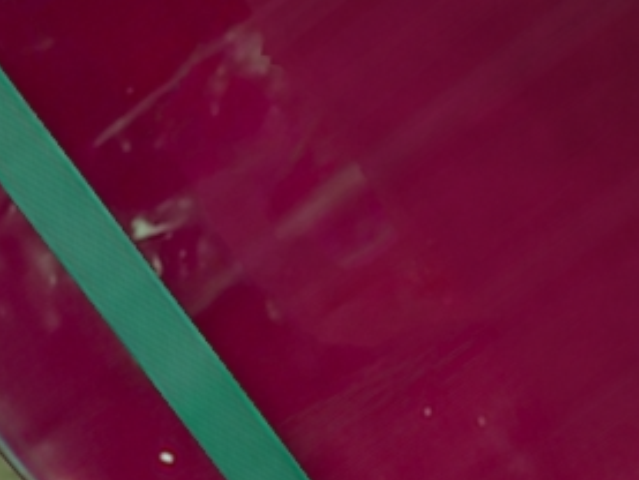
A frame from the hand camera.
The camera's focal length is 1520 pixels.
Q1. At what distance from the camera does the surface at 40,68 appear? Roughly is fine.
A1. Roughly 34 cm.

Q2. please estimate depth for the surface at 169,423
Roughly is fine.
A2. Roughly 36 cm.

Q3. Distance from the surface at 40,68 to the surface at 169,423? Roughly is fine.
A3. Roughly 9 cm.

Q4. Depth reading at the surface at 98,137? Roughly is fine.
A4. Roughly 34 cm.

Q5. How much distance lies between the surface at 384,444 and the surface at 33,45, point to point? Roughly is fine.
A5. Roughly 12 cm.

Q6. Depth to the surface at 100,24, please. Roughly is fine.
A6. Roughly 34 cm.

Q7. what is distance of the surface at 384,444 to the camera
Roughly is fine.
A7. Roughly 35 cm.

